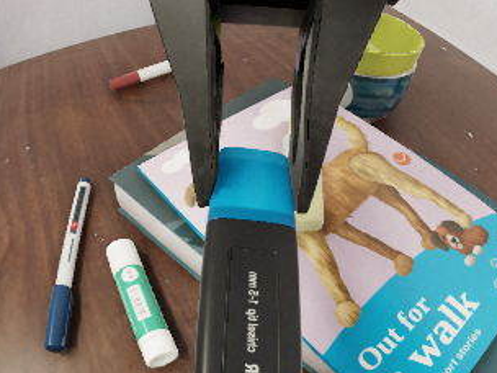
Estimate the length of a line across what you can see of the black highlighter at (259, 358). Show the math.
True size ≈ 2.5 cm
Endpoints: (194, 358), (302, 358)
Size in the image = 302 − 194 = 108 px
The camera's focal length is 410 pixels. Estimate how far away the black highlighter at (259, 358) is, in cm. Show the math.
Distance = focal length × true size ÷ size in the image = 410 × 2.5 ÷ 108 = 9.5 cm
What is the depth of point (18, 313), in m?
0.232
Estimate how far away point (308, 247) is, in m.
0.223
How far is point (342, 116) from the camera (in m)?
0.296
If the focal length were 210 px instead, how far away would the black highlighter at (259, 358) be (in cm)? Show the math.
Distance = focal length × true size ÷ size in the image = 210 × 2.5 ÷ 108 = 4.9 cm
